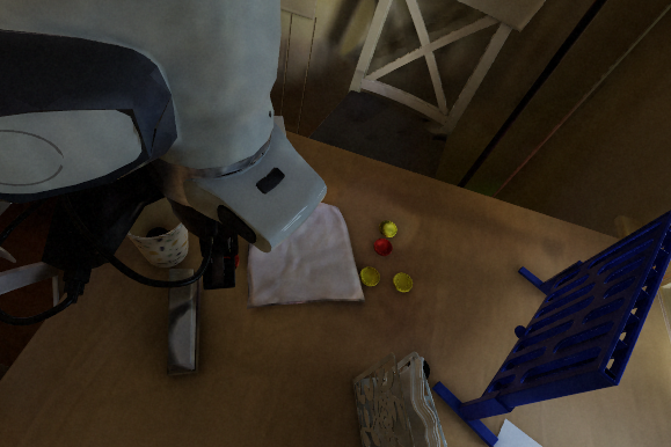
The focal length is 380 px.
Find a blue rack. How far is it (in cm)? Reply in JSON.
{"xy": [570, 323], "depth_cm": 44.0}
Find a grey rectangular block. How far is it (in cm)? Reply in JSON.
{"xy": [181, 327], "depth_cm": 46.5}
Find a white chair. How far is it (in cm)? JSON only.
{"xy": [388, 121], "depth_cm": 115.8}
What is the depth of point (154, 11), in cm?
14.0
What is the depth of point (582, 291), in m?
0.486
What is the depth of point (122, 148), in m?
0.165
